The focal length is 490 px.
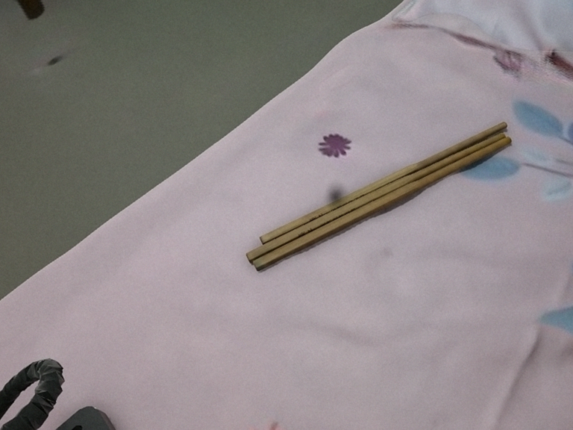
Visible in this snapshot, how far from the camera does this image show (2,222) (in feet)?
3.621

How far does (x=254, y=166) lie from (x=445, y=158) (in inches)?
5.86

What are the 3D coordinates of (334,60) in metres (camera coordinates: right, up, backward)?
(0.045, 0.145, -0.458)

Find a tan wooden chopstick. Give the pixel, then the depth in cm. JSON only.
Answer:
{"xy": [272, 245], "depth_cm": 34.7}

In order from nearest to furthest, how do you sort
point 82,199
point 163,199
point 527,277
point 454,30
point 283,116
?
point 527,277 < point 163,199 < point 283,116 < point 454,30 < point 82,199

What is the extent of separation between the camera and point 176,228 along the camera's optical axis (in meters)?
0.378

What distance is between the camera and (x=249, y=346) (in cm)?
31.4

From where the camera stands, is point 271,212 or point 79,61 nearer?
point 271,212

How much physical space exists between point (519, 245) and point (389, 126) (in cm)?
13.7

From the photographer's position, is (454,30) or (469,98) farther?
(454,30)

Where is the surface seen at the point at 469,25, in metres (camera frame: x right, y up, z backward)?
(0.170, 0.176, -0.454)

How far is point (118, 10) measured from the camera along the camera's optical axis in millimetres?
1442

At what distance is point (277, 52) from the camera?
4.005ft

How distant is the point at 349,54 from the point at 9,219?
957 mm

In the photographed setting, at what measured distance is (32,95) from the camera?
1314 mm

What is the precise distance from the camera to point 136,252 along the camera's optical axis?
0.372 meters

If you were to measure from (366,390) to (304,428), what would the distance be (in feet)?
0.138

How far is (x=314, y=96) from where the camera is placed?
434mm
